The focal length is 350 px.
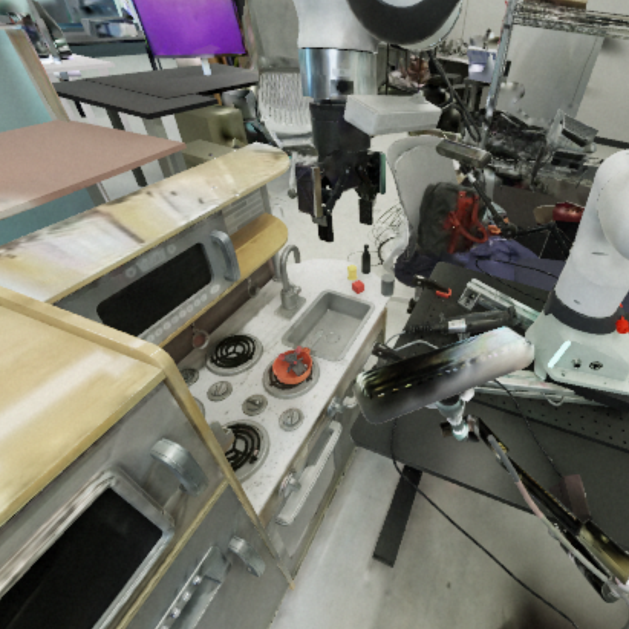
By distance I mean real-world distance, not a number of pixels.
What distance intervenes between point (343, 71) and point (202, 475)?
1.565ft

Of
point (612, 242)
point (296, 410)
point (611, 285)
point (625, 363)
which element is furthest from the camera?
point (296, 410)

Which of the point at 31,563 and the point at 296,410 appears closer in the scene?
the point at 31,563

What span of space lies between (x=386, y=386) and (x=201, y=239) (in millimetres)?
525

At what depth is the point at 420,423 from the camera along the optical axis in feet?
2.07

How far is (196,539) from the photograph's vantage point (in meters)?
0.57

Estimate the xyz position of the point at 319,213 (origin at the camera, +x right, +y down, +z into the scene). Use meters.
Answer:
(0.022, -0.129, 0.427)

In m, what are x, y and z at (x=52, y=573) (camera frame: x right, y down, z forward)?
(-0.193, 0.209, 0.393)

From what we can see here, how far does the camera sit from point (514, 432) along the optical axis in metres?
0.58

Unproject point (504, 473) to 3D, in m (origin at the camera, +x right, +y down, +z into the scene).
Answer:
(0.337, 0.266, 0.540)

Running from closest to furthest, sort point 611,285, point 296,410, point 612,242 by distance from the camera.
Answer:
point 612,242 < point 611,285 < point 296,410

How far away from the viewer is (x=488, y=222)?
1.27m

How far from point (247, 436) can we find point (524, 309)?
0.69 metres

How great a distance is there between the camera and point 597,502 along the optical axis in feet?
1.56

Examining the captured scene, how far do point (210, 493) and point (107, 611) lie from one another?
0.14m

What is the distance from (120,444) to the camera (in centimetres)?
40.3

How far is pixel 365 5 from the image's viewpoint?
0.829ft

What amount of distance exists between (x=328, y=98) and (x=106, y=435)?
38.8 cm

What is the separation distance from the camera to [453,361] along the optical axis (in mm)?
282

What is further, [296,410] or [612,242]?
[296,410]

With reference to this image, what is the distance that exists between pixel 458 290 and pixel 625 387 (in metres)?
0.45

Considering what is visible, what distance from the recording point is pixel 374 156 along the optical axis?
46.2cm
